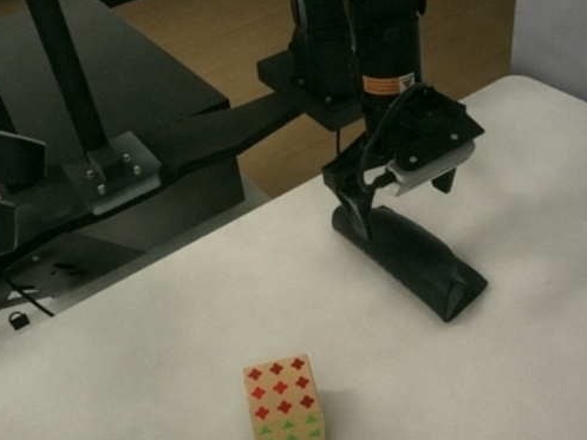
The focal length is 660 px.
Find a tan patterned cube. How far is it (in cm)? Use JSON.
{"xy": [294, 432], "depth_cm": 53.1}
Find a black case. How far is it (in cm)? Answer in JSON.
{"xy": [456, 282], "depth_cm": 63.1}
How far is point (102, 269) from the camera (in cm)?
97.9
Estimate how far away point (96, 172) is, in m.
0.84
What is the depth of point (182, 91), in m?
1.02
